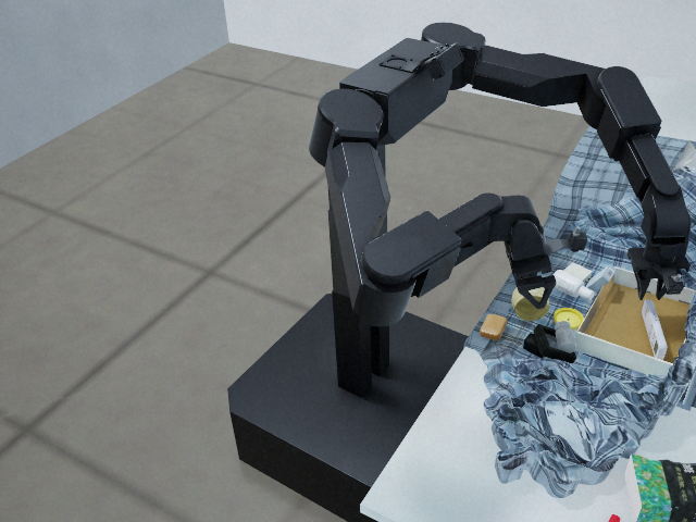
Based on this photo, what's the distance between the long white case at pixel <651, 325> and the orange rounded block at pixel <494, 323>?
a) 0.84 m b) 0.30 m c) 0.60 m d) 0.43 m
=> b)
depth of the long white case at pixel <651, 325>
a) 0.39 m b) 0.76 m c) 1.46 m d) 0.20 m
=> c)
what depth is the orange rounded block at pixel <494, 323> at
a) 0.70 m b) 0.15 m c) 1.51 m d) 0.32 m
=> c)
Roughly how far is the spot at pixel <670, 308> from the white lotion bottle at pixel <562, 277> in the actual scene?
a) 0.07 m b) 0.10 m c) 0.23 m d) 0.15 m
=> c)
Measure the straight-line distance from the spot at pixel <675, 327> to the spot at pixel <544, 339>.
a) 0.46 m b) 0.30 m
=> b)
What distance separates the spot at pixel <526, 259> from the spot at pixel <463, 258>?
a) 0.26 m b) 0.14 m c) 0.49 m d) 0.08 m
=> b)
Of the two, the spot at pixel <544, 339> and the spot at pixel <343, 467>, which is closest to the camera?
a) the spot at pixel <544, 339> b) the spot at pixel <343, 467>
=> a)
